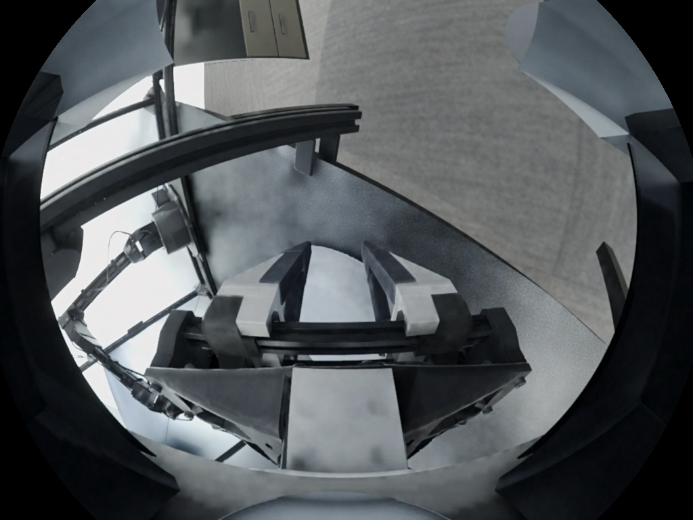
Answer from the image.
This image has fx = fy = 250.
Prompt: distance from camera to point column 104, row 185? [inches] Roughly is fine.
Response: ~3 in

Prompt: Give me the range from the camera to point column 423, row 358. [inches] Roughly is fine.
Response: ~4 in

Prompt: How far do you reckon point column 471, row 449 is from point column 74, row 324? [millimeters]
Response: ~783 mm

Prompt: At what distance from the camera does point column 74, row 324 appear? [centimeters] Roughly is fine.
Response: ~30 cm

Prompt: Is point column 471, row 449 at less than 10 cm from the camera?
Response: no

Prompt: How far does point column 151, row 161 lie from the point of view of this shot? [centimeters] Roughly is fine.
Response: ~9 cm

